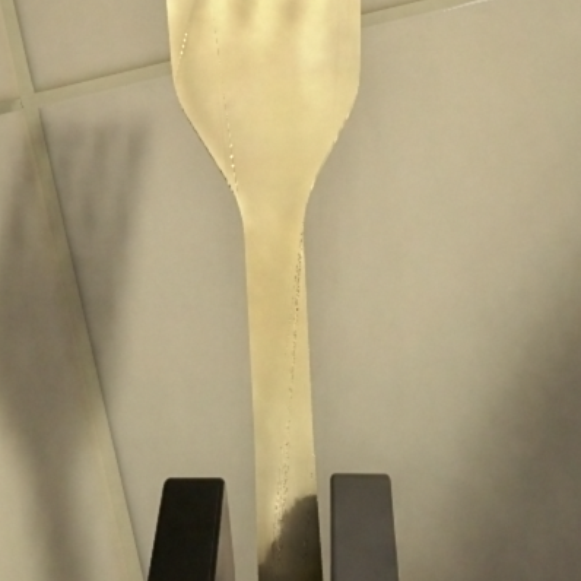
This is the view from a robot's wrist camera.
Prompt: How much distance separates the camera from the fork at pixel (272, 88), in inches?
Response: 4.3 inches

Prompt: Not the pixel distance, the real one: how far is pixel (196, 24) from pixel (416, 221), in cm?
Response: 7.5 centimeters

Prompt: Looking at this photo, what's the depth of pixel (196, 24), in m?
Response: 0.113 meters

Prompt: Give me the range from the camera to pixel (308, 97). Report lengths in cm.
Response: 11.0 centimeters

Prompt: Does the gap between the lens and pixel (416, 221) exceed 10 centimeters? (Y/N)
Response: Y

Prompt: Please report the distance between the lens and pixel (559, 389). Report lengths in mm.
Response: 168 millimeters

